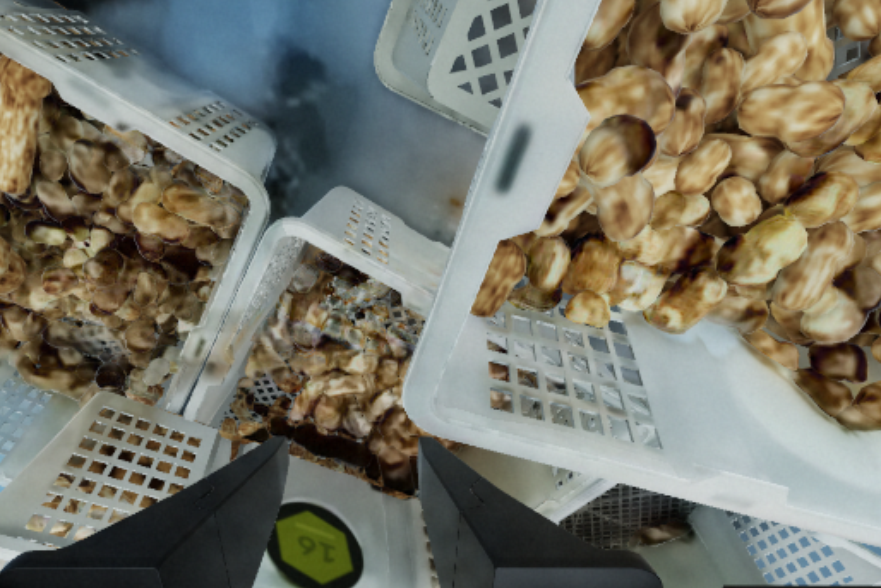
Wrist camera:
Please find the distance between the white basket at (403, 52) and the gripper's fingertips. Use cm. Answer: 31.8 centimetres
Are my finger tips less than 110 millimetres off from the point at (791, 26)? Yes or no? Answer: no
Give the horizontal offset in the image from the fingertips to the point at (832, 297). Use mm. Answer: 238 millimetres right
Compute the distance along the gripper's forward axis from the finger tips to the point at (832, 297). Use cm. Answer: 11.4 centimetres
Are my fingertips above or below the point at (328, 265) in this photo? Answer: below
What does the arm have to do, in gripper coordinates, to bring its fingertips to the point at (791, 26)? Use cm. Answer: 18.0 centimetres right, 12.1 centimetres up, 12.5 centimetres forward
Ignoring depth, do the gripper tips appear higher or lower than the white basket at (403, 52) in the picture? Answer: lower
